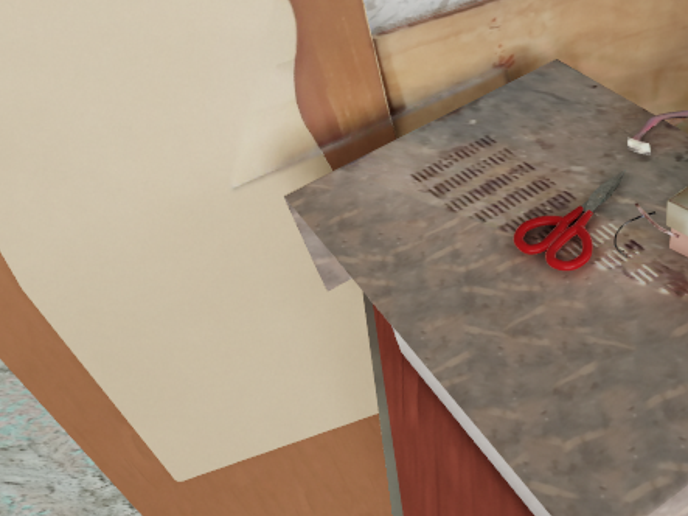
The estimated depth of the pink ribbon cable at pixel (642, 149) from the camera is 64.0 centimetres.
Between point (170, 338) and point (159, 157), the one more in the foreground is point (159, 157).
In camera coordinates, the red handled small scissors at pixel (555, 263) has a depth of 58.1 centimetres.
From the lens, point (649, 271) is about 55.9 centimetres away.
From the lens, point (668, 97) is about 87.5 centimetres away.
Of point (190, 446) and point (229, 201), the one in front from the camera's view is point (229, 201).
